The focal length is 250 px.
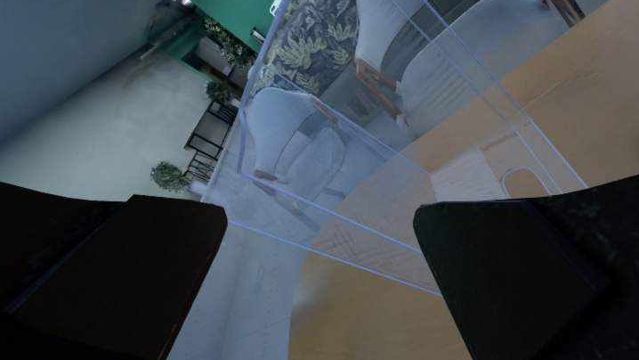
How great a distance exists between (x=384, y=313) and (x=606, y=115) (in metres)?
0.372

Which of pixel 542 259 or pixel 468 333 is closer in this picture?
pixel 542 259

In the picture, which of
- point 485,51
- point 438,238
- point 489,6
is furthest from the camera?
point 489,6

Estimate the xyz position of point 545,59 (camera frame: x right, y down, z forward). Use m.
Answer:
(0.334, -0.177, 0.362)

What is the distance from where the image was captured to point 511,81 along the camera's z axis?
1.279 feet

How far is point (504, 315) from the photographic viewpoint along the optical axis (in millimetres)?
59

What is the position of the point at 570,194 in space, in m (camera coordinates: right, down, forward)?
(0.045, 0.003, 0.044)

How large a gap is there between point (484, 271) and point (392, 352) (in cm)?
35.7

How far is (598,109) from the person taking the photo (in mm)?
285

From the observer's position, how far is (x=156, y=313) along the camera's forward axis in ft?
0.223

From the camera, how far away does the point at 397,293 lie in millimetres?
377

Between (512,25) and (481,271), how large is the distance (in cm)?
86.4

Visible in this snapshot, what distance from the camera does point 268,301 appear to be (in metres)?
1.774

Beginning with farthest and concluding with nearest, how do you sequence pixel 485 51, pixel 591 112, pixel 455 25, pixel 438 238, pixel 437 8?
pixel 437 8 > pixel 455 25 > pixel 485 51 > pixel 591 112 > pixel 438 238

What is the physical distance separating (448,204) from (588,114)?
1.172 ft

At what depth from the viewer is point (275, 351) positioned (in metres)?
1.462

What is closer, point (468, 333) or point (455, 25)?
point (468, 333)

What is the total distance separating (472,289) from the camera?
7.1cm

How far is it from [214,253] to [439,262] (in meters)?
0.088

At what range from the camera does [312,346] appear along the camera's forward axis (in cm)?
46.2

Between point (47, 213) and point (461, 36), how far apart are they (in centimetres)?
100.4

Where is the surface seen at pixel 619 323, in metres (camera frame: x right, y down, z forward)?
(0.047, 0.022, 0.038)

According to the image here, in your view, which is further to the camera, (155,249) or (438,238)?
(438,238)
